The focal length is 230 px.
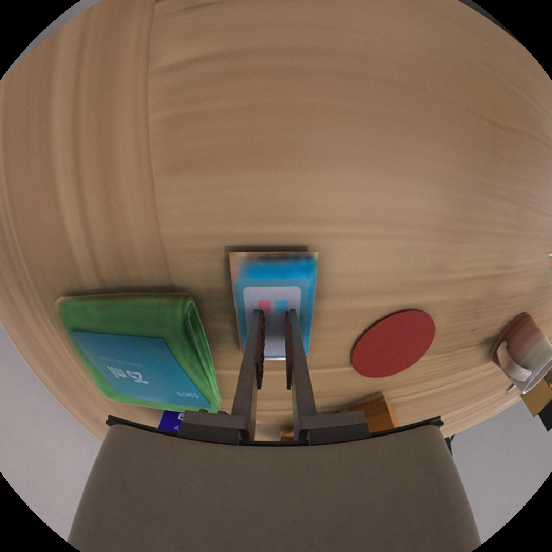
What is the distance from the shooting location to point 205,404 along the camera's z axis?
190 mm

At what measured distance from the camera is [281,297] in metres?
0.147

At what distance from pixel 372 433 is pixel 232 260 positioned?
122 millimetres

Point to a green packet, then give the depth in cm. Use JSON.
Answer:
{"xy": [147, 379], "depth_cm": 17.3}

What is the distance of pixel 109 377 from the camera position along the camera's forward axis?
0.182 m

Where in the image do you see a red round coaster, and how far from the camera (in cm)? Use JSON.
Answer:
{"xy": [388, 334], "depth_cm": 18.9}

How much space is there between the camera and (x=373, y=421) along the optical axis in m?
0.214

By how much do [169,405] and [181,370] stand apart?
0.085 metres

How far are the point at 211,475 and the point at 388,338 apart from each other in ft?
0.606

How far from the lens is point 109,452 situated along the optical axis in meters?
0.053

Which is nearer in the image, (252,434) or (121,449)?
(121,449)

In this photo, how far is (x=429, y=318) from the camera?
0.182 metres

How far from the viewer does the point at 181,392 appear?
0.592ft

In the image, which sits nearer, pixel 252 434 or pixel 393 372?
pixel 252 434

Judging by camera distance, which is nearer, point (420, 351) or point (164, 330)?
point (164, 330)

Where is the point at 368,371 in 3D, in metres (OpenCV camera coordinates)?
(0.095, 0.098, 0.213)

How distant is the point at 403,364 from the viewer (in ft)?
0.694

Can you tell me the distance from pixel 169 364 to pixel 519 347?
15.62 inches

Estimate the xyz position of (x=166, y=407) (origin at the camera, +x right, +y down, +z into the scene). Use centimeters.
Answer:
(-12.0, 14.5, 21.0)
